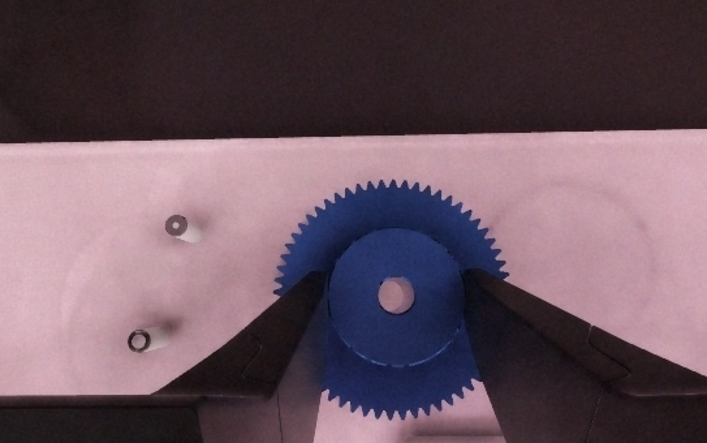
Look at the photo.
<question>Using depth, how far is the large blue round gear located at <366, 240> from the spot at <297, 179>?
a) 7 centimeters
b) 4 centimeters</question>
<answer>a</answer>
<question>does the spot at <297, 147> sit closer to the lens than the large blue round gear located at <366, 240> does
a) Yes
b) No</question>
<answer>b</answer>
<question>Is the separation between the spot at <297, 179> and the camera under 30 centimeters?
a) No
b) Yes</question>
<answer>b</answer>
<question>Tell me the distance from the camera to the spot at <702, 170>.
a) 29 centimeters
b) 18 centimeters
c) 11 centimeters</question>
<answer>b</answer>
